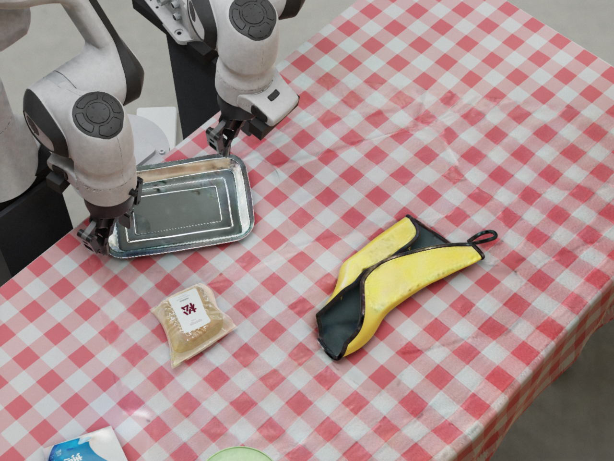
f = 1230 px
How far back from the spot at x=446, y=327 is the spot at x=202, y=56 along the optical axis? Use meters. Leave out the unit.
0.30
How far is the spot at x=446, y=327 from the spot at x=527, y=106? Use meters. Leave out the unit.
0.48
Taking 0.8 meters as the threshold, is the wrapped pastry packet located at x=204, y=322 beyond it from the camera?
Yes
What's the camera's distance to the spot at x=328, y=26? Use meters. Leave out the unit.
2.27
